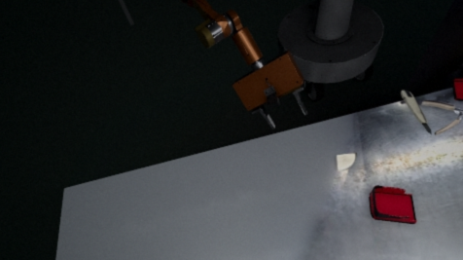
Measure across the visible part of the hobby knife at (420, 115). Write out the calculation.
Real span ~ 15.7 cm
Opposite edges: (403, 90), (431, 132)
Span in pixels = sqrt((431 - 403)**2 + (132 - 90)**2) = 50 px
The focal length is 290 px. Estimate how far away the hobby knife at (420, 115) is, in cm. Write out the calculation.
Depth = focal length * real span / span in pixels = 290 * 15.7 / 50 = 91.1 cm
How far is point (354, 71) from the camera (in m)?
1.518
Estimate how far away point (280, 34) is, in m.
1.649
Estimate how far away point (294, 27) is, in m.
1.654
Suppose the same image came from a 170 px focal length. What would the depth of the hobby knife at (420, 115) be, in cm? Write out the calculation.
Depth = focal length * real span / span in pixels = 170 * 15.7 / 50 = 53.4 cm
